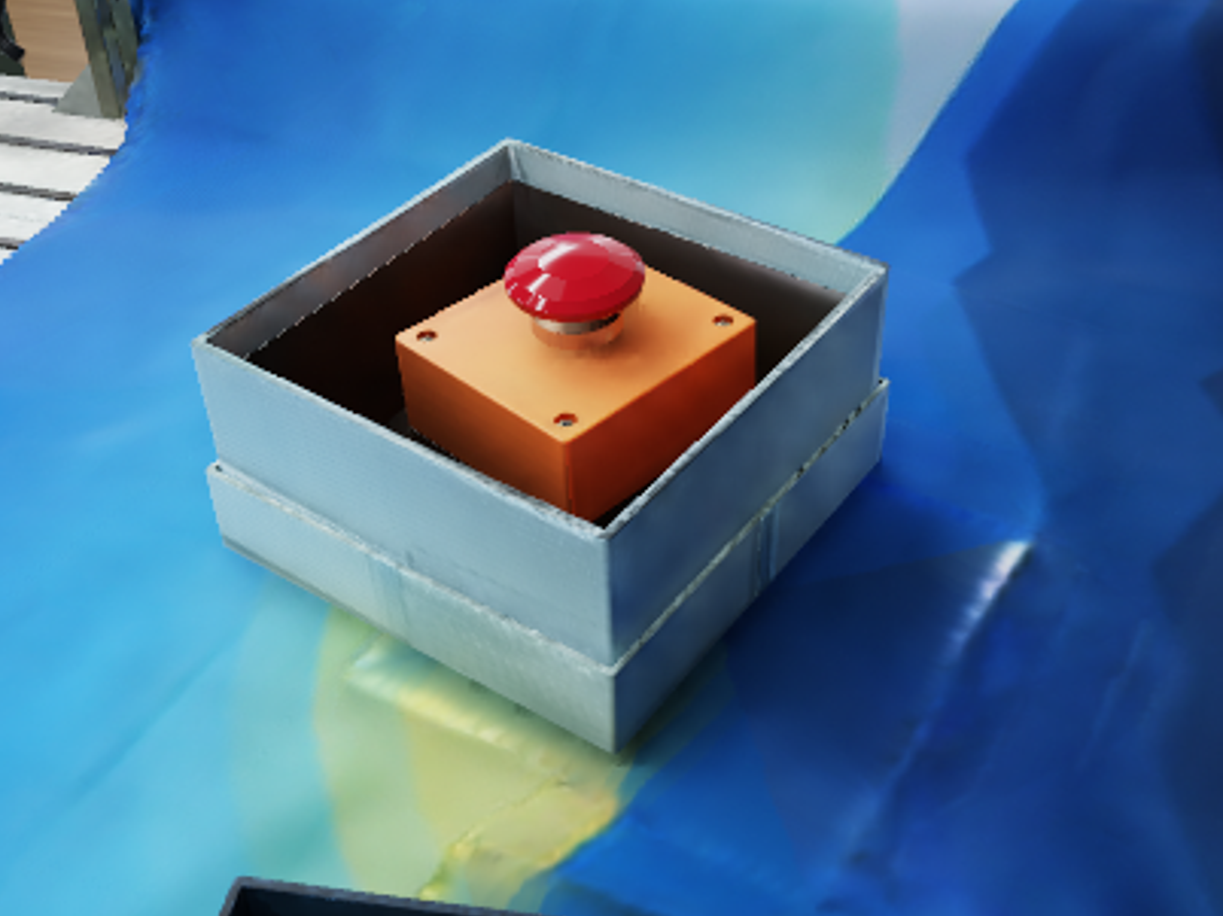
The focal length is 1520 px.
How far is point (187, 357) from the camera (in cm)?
55.7
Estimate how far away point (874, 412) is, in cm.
47.5
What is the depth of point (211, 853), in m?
0.38
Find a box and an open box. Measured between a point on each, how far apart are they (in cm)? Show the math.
Box: pixel (375, 585), depth ≈ 43.0 cm
Open box: pixel (314, 363), depth ≈ 47.3 cm
Difference in the image plane ≈ 6.9 cm
Depth difference = 47.3 − 43.0 = 4.3 cm
Straight-line distance = √(difference in the image plane² + depth difference²) = √(6.9² + 4.3²) = 8.1 cm
